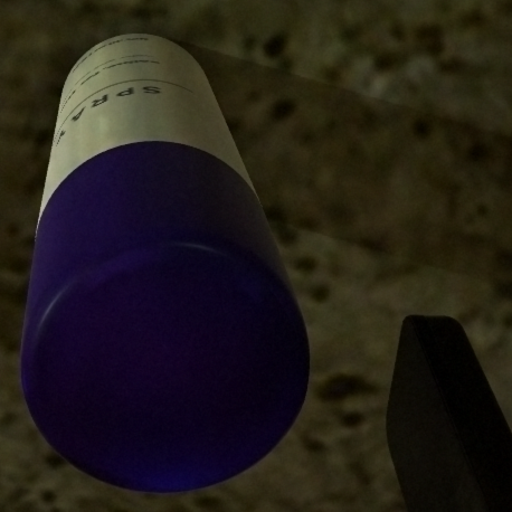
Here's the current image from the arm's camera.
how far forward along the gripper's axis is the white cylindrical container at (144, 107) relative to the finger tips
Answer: 0.037m.
